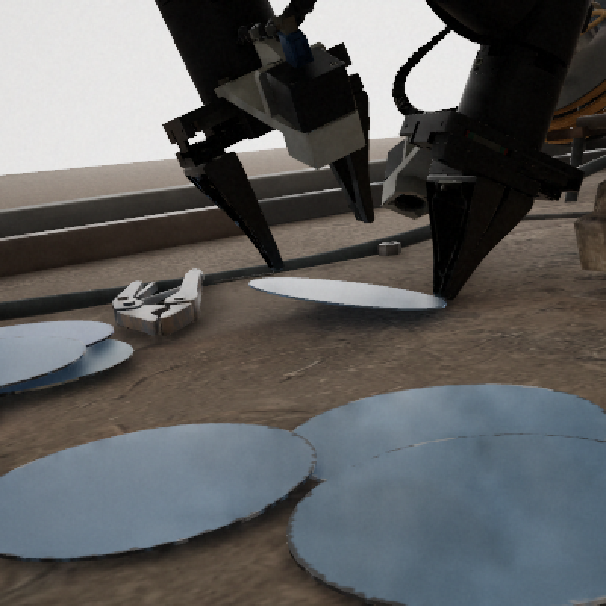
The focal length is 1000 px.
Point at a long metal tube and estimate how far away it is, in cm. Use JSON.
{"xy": [56, 247], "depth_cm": 96.7}
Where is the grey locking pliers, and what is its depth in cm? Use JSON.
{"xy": [173, 314], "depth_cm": 58.6}
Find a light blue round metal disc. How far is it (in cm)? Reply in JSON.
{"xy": [384, 296], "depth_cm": 59.6}
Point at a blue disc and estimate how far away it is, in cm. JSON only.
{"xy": [140, 470], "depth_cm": 34.7}
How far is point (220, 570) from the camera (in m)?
0.270
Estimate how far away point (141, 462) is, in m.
0.355
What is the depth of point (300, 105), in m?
0.458
